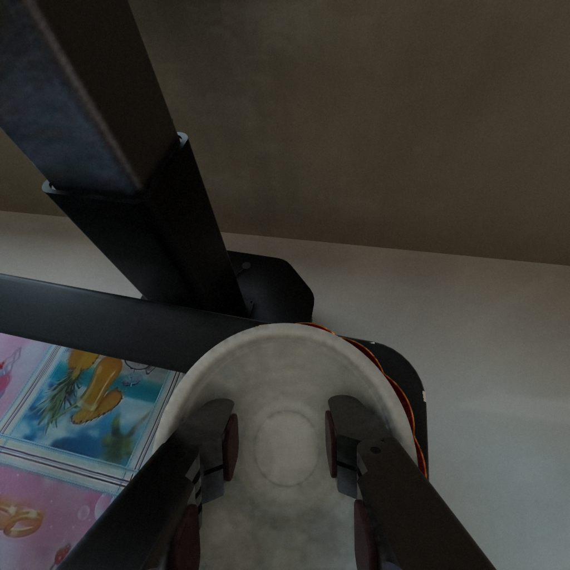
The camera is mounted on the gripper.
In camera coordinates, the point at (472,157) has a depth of 33.6 inches.
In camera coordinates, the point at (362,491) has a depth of 4.4 inches.
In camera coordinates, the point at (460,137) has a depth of 31.9 inches.
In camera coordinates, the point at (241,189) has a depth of 43.4 inches.
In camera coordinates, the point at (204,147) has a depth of 38.1 inches.
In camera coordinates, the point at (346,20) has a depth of 25.0 inches.
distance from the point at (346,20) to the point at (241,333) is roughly 30.8 inches
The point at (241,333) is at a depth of 7.9 inches.
